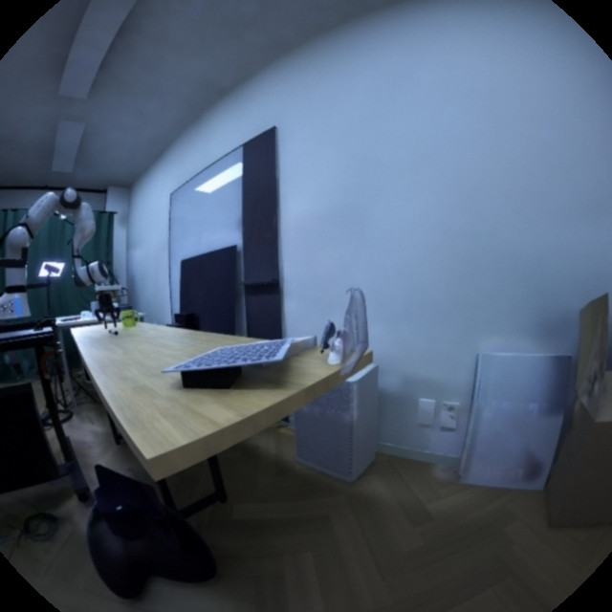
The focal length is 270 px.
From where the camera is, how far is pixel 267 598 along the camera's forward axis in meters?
0.432

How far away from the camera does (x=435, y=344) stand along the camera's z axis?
3.404 ft

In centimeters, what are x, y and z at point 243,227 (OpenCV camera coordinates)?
(-40.9, -51.5, 168.2)

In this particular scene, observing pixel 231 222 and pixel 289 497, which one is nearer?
pixel 289 497

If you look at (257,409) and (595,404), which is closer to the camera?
(257,409)

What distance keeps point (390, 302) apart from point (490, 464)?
845mm

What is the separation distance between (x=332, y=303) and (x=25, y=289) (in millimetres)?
1492

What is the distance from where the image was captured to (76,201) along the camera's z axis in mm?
879

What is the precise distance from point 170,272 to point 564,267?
2880 millimetres

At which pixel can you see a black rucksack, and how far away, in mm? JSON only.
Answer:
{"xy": [123, 546], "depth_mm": 401}

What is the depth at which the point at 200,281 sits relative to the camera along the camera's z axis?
1998mm

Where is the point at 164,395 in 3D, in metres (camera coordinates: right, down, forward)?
(-0.222, 0.141, 0.370)

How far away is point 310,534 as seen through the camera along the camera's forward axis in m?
0.710

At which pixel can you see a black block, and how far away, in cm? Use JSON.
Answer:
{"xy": [220, 381], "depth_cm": 39.9}

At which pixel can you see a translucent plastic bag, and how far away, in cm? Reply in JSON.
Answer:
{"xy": [349, 361], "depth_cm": 46.4}

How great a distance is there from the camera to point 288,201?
1.457 metres

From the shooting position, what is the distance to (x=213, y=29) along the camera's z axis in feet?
3.439

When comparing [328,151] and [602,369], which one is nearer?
[602,369]

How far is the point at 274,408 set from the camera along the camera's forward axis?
1.137 ft

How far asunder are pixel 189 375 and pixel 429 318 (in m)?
0.959
